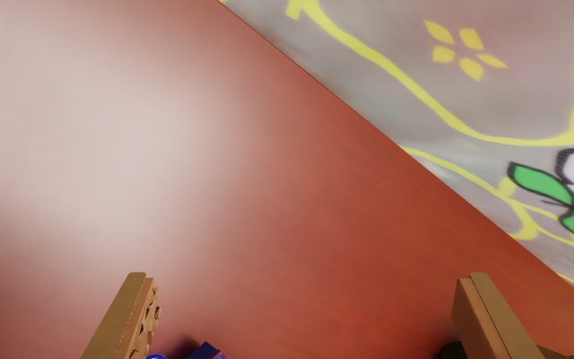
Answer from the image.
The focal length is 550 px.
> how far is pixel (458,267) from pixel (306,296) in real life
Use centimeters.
17.4
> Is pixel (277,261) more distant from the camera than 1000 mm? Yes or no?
no
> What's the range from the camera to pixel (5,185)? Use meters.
0.305
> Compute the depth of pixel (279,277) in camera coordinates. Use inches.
16.1
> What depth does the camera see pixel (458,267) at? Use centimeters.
51.7
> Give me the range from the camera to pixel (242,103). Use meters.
0.381
